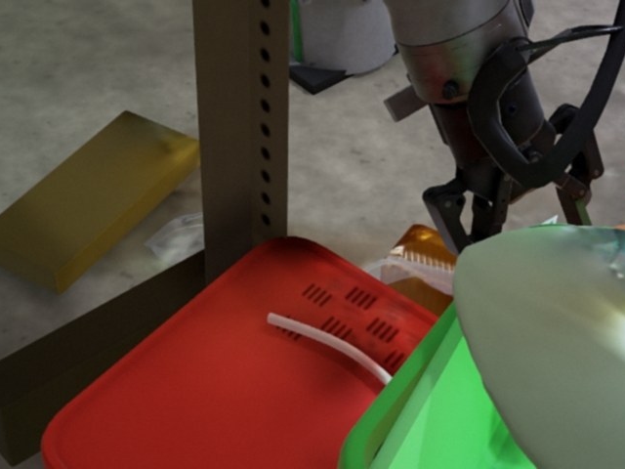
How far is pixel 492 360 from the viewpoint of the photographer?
0.755 m

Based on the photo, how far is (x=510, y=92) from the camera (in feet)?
2.996

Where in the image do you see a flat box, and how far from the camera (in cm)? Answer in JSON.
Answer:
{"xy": [44, 256], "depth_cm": 117.1}

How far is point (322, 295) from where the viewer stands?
98.8 centimetres

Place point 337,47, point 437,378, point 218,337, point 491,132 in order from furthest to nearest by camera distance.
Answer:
point 337,47
point 218,337
point 491,132
point 437,378

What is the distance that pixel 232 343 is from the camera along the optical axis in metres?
0.950

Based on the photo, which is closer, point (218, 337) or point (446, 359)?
point (446, 359)

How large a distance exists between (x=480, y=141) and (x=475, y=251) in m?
0.108

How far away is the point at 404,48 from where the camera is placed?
90.6 centimetres

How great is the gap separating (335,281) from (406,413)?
9.78 inches

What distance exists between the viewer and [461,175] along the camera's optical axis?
96.6cm

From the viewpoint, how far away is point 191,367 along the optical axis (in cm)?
93.2

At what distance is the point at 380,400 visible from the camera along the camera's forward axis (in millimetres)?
775

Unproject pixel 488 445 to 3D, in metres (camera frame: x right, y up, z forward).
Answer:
(0.116, -0.138, 0.844)

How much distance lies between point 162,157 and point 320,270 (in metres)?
0.328

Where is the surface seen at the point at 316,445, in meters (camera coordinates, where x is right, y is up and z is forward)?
(0.003, -0.145, 0.883)

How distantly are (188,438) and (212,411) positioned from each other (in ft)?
0.091

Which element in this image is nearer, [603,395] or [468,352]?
[603,395]
